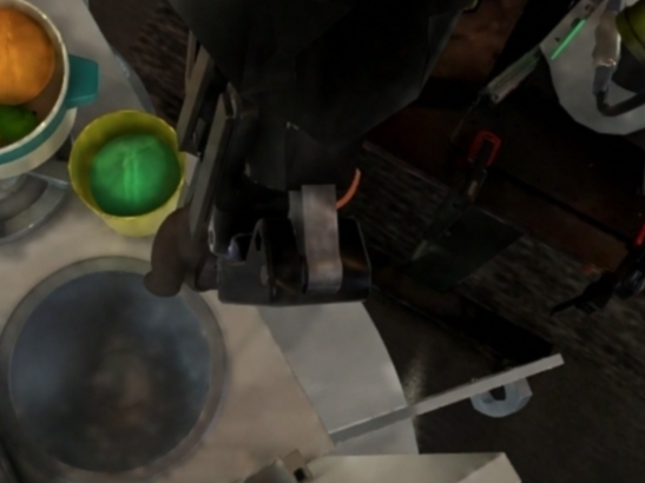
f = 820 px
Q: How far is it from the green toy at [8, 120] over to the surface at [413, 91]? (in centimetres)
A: 42.7 centimeters
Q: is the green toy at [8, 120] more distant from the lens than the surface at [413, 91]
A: yes
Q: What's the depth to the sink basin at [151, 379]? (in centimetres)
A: 64.2 centimeters
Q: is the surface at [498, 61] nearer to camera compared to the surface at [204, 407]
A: no
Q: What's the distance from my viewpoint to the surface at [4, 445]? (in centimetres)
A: 55.5 centimeters
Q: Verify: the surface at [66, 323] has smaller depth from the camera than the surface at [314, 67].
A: no
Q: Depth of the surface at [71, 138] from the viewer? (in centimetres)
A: 60.7 centimeters
